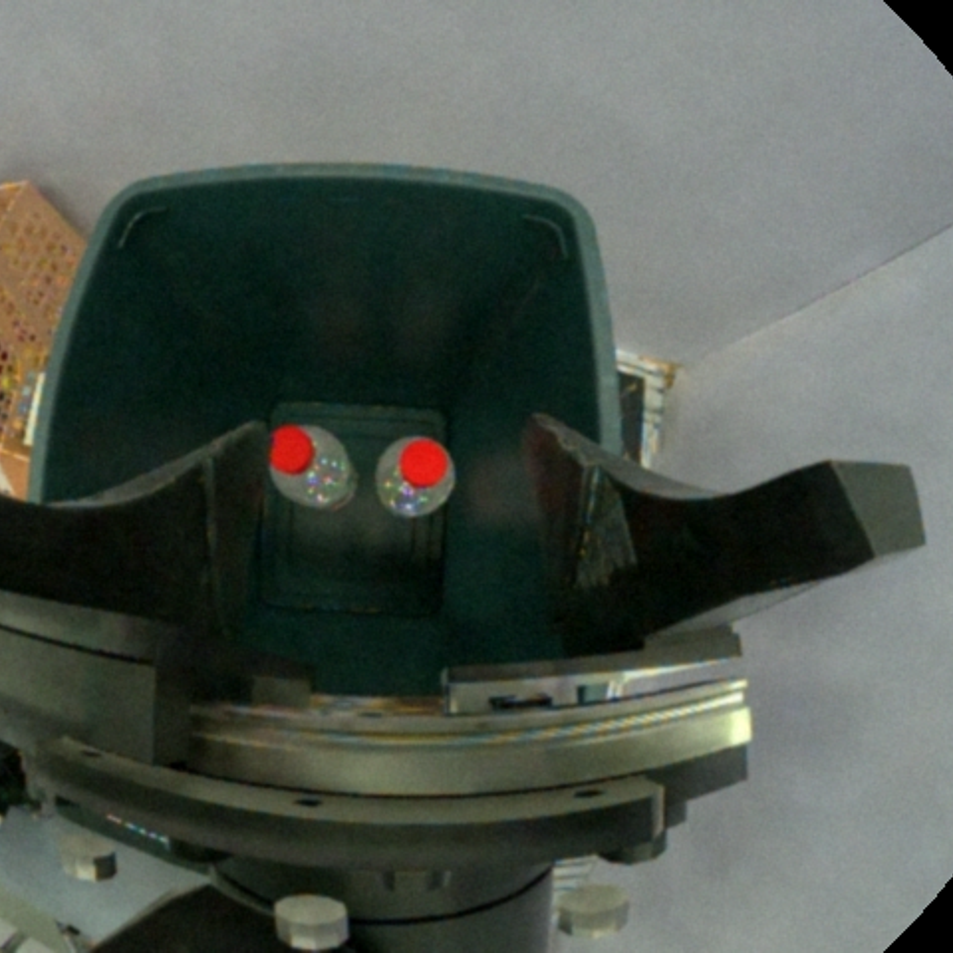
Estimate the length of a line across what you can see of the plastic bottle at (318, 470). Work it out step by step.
Physical span ≈ 5.8 cm
Endpoints: (295, 502), (339, 442)
Span in pixels = √((339 − 295)² + (502 − 442)²) = 74 px
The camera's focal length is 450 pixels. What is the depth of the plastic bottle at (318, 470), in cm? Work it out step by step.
Distance from the camera = focal length × physical span ÷ span in pixels = 450 × 5.8 ÷ 74 = 35.3 cm
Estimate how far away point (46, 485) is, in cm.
15.5
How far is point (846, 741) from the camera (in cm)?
21.8
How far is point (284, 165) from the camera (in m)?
0.180
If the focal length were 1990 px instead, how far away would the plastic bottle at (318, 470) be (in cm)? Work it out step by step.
Distance from the camera = focal length × physical span ÷ span in pixels = 1990 × 5.8 ÷ 74 = 156.0 cm
